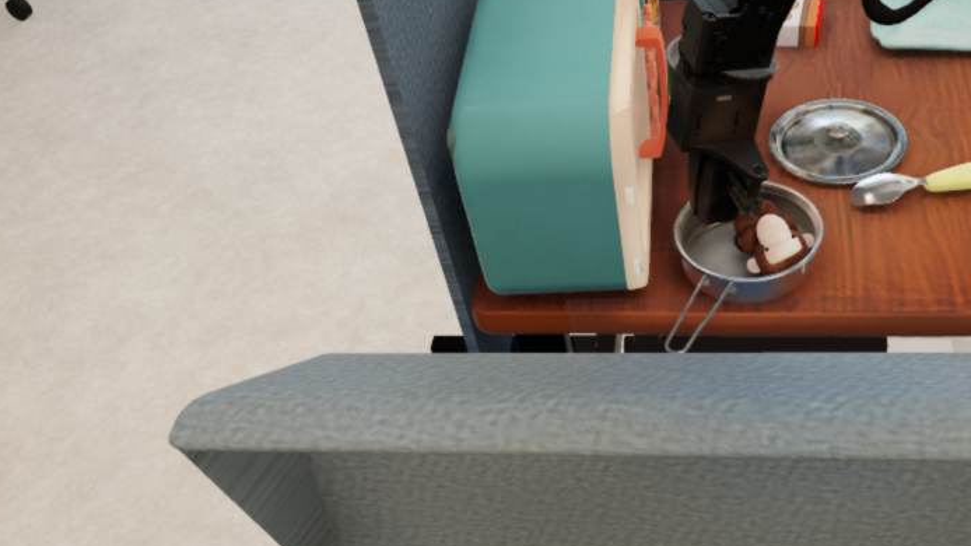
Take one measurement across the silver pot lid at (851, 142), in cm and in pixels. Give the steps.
Physical span ≈ 10.0 cm
Edge pixels: (768, 142), (908, 142)
Span in pixels = 908 − 768 = 140 px
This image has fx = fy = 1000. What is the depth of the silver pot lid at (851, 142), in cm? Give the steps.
Distance from the camera = focal length × physical span ÷ span in pixels = 1000 × 10.0 ÷ 140 = 71.4 cm
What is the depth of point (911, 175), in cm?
71.4
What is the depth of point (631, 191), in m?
0.576
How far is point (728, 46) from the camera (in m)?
0.542
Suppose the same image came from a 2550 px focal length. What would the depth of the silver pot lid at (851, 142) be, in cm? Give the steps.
Distance from the camera = focal length × physical span ÷ span in pixels = 2550 × 10.0 ÷ 140 = 182.1 cm
